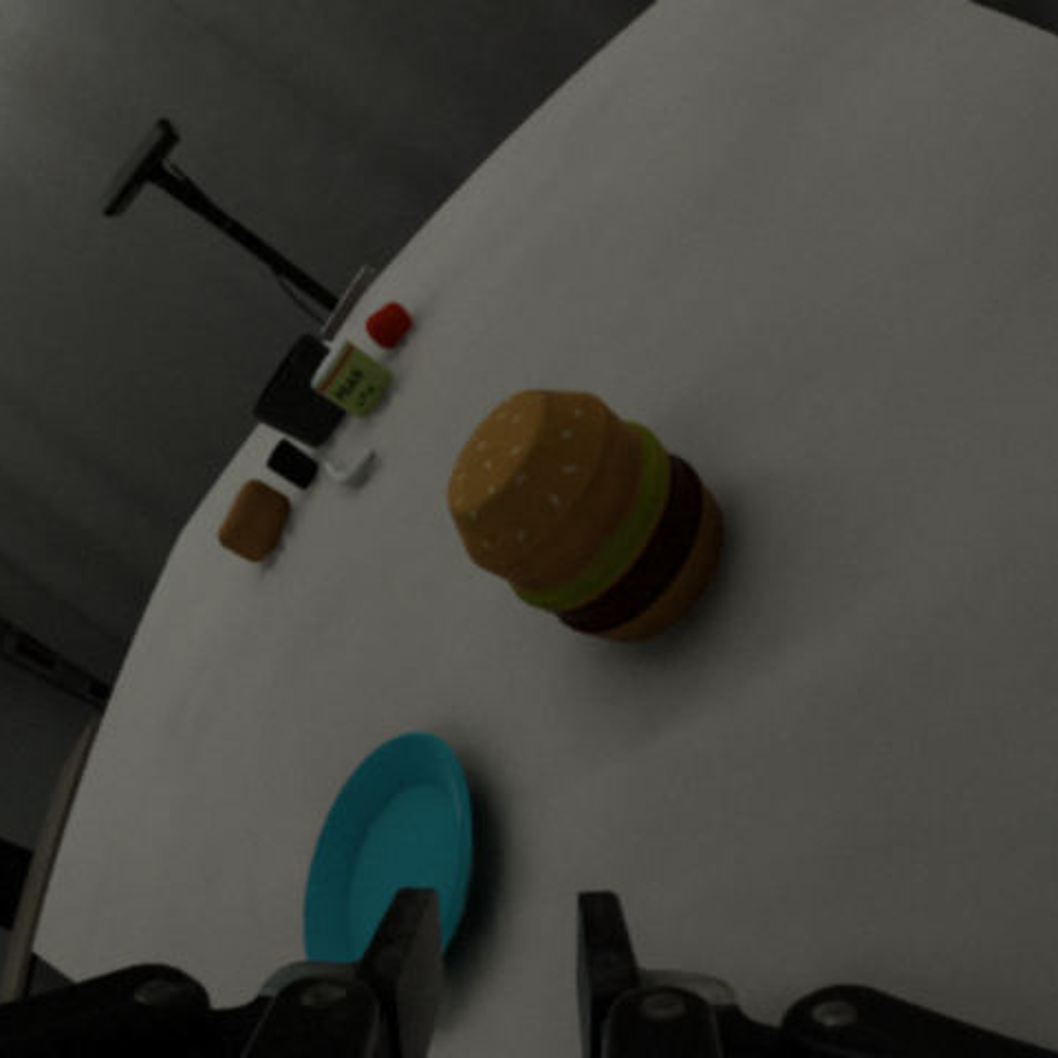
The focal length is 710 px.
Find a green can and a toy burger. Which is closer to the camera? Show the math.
Green can: at (344, 371), depth ≈ 51.2 cm
Toy burger: at (587, 519), depth ≈ 15.2 cm
Depths: 15.2 < 51.2
Closer to the camera: toy burger
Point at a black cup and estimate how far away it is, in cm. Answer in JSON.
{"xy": [305, 472], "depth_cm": 57.5}
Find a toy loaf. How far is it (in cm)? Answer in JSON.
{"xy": [250, 534], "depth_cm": 54.7}
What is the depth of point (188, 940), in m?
0.320
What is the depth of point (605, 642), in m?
0.195
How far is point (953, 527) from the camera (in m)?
0.127
